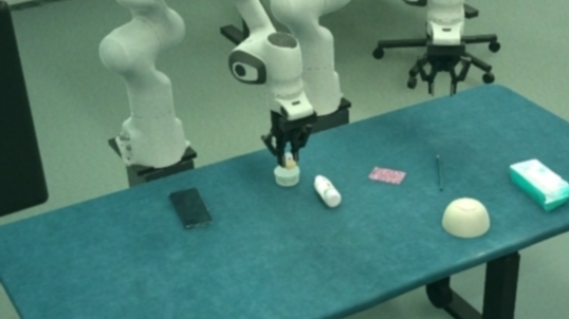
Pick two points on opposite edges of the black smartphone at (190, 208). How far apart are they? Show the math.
Real span ≈ 7.6 cm
Endpoints: (177, 215), (204, 202)
Apparent span = √((204 - 177)² + (215 - 202)²) = 30 px
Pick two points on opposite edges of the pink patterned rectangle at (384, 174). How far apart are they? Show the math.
Real span ≈ 8.7 cm
Endpoints: (371, 172), (403, 178)
Apparent span = √((403 - 371)² + (178 - 172)²) = 33 px
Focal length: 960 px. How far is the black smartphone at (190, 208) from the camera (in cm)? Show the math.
Depth = focal length · real span / apparent span = 960 · 7.6 / 30 = 243.2 cm
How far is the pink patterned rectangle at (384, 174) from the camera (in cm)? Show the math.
Depth = focal length · real span / apparent span = 960 · 8.7 / 33 = 253.1 cm
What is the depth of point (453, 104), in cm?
282.0
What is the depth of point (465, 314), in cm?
310.8
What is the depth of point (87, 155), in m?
4.055
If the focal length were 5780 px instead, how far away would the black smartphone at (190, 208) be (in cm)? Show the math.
Depth = focal length · real span / apparent span = 5780 · 7.6 / 30 = 1464.3 cm
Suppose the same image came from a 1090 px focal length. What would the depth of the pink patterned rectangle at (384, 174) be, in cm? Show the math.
Depth = focal length · real span / apparent span = 1090 · 8.7 / 33 = 287.4 cm
